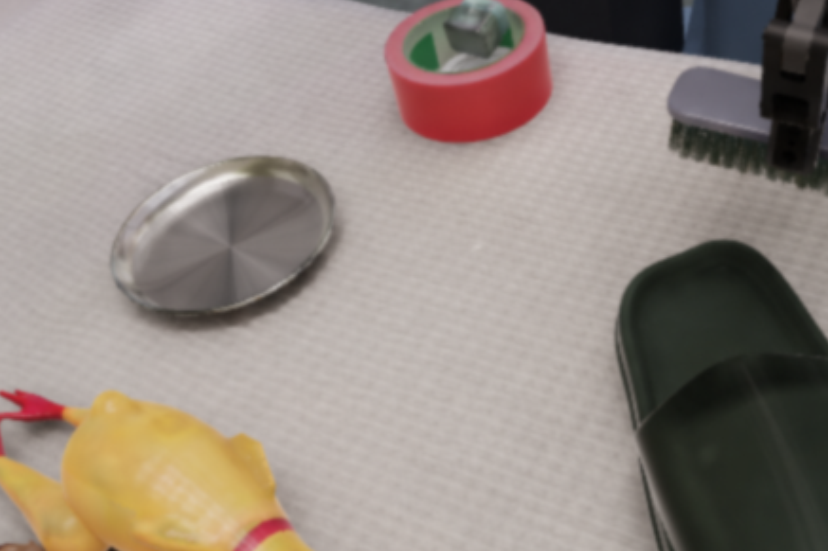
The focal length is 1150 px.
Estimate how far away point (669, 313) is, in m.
0.567
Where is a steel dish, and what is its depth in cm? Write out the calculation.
Position in the image: (287, 216)
Endpoints: (113, 279), (333, 191)
Span in pixels = √((333 − 113)² + (279 − 191)²) = 237 px
Real span ≈ 13.7 cm
Depth = focal length × real span ÷ span in pixels = 1150 × 13.7 ÷ 237 = 66.5 cm
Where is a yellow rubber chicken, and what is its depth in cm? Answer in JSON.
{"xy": [131, 485], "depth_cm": 49.1}
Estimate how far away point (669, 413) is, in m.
0.459
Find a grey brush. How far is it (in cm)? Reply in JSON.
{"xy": [720, 110], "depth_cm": 53.2}
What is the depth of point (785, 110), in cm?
46.8
